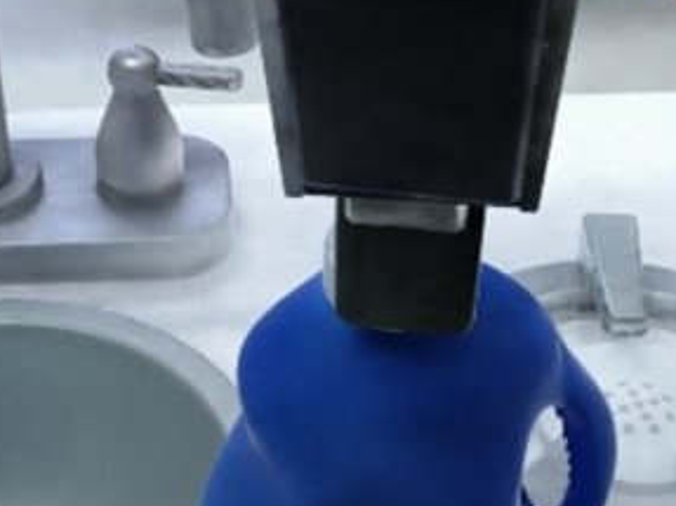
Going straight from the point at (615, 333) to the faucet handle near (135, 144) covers 6.2 inches.
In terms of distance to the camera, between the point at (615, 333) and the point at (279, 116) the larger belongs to the point at (615, 333).
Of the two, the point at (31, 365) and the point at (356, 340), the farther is the point at (31, 365).
